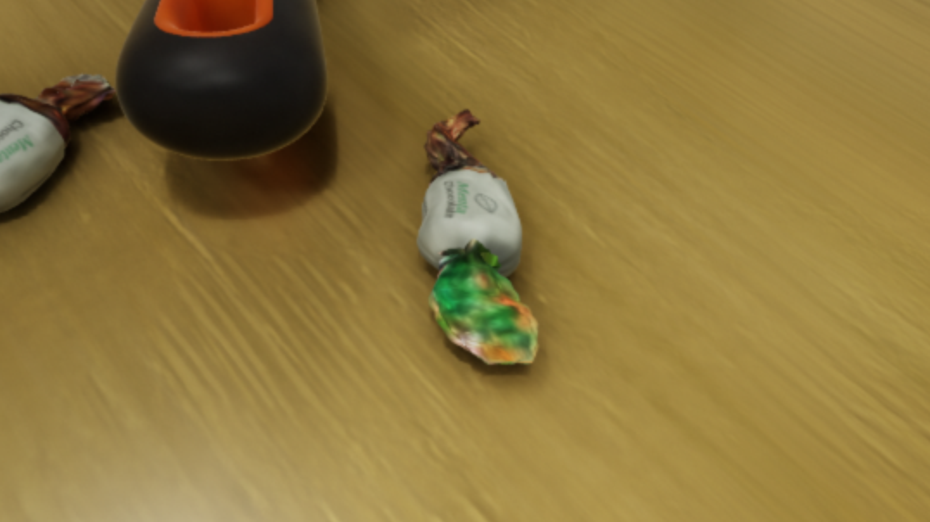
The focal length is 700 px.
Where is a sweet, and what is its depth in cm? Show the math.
Position in the image: (477, 227)
Opposite edges: (419, 250), (521, 232)
Size in pixels = √((521 − 419)² + (250 − 232)²) = 104 px
Real size ≈ 2.1 cm
Distance from the camera = focal length × real size ÷ size in pixels = 700 × 2.1 ÷ 104 = 14.1 cm
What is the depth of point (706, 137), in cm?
19.1
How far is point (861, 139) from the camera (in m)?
0.200
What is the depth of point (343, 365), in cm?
13.1
